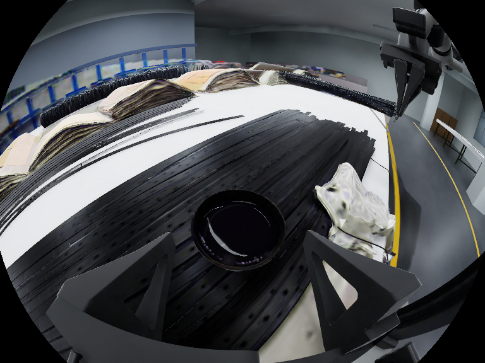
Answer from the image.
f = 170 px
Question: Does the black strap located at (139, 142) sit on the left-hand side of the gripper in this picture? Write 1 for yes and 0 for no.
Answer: 1

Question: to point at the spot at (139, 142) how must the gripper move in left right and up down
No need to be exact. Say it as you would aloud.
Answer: left: twenty-one centimetres and up: two centimetres

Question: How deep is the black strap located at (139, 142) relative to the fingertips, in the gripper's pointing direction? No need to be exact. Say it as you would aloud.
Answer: twenty-five centimetres

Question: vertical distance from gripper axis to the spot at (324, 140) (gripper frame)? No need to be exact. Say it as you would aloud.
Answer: up: two centimetres

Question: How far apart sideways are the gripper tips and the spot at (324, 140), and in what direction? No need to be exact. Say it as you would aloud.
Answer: right: eighteen centimetres

